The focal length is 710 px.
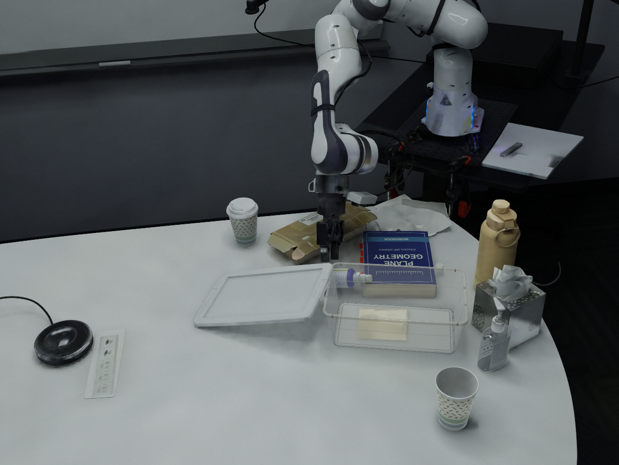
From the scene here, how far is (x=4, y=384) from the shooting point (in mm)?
1637

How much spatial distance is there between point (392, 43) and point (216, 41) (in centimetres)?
72.2

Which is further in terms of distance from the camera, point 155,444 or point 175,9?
point 175,9

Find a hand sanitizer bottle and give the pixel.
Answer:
[498,346]

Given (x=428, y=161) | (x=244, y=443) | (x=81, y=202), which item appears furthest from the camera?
(x=81, y=202)

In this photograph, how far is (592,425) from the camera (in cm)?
235.9

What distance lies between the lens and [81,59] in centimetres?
277.7

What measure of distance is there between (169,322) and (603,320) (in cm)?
179.5

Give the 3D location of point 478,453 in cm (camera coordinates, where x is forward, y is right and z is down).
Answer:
(142.9, 34.2, 44.5)

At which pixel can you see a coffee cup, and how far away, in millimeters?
(245, 233), 2002 millimeters

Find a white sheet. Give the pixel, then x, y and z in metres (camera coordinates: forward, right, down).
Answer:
(440,222), at (2.065, 0.381, -0.030)

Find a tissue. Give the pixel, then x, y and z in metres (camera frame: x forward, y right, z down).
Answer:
(508, 277), at (1.591, 0.446, 0.100)

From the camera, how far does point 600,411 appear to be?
94.63 inches

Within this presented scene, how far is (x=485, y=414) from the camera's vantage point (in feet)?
4.949

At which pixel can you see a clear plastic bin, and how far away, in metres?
(427, 288), 1.767 metres

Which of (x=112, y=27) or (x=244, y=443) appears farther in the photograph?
(x=112, y=27)

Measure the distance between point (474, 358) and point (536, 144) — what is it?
0.816m

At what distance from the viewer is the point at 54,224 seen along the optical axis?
126.73 inches

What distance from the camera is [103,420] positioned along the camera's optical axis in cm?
153.8

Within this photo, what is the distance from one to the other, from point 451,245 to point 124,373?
0.950m

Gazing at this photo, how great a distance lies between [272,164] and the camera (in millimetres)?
3180

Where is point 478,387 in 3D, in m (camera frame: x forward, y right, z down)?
(1.421, 0.338, 0.311)
